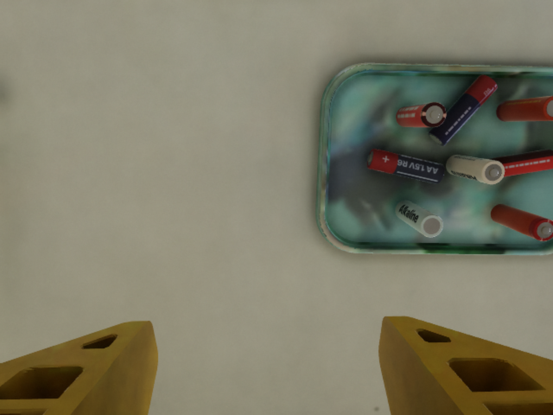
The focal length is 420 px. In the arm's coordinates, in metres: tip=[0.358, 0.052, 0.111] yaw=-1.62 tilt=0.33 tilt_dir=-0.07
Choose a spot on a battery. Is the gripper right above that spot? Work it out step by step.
Battery: at (416, 212)
Spot straight below the gripper: (266, 197)
Offset right in the image ≈ 0.090 m
Offset up in the image ≈ -0.005 m
Image right, in the arm's axes = (cos(yaw), sin(yaw)) = (cos(-1.62), sin(-1.62)) = (-0.049, -0.999)
Image up, in the arm's axes = (-sin(yaw), cos(yaw)) = (0.999, -0.049)
Move = offset right × image right + offset up × image up = 0.090 × (-0.049, -0.999) + (-0.005) × (0.999, -0.049) = (-0.009, -0.090) m
Goal = tip + move = (0.358, 0.052) + (-0.009, -0.090) = (0.349, -0.038) m
Distance to move = √((-0.009)² + (-0.090)²) = 0.090 m
Lined up (within 0.02 m)? 0.090 ≥ 0.02, so no
